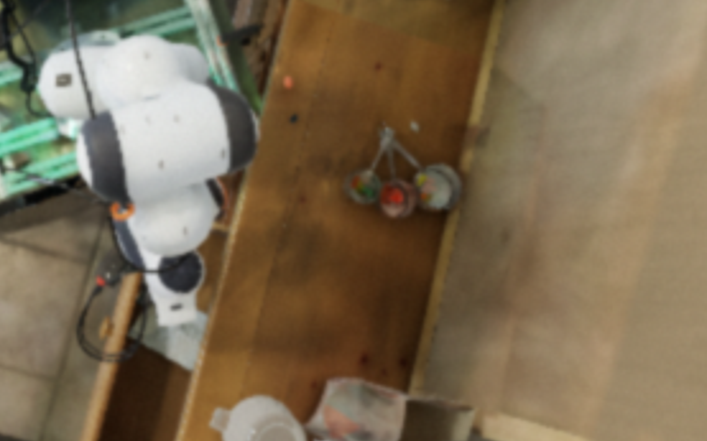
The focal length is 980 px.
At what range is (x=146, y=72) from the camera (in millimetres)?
1151

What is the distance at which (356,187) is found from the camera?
183.0cm

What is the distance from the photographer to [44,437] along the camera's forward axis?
8.073 ft

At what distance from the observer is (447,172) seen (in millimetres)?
1877

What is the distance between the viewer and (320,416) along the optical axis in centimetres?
172.2

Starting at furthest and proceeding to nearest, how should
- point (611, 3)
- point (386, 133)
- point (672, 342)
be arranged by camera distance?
point (386, 133)
point (611, 3)
point (672, 342)

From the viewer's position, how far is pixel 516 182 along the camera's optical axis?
171.6 centimetres

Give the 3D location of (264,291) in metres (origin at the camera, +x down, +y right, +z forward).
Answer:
(0.127, -0.162, 1.775)

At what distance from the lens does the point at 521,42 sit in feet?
5.975

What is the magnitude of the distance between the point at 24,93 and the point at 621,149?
1025 millimetres

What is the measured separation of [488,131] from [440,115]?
0.350 ft

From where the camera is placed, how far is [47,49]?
1.723 meters

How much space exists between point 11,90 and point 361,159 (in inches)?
26.04

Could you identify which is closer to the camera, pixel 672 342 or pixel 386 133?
pixel 672 342

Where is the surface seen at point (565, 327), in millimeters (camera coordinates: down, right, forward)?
(151, 298, 1503)

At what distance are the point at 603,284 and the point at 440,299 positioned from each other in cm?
43.2

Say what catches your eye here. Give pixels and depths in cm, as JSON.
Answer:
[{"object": "crumpled bag", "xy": [430, 424], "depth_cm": 170.8}, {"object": "plastic measuring jug", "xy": [271, 439], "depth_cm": 164.1}]
